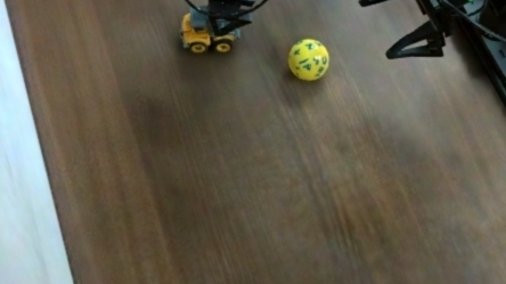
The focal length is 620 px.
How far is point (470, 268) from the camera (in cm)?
92.0
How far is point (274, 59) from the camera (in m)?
1.050
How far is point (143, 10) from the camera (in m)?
1.086
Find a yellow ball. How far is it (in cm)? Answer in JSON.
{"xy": [312, 62], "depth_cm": 98.5}
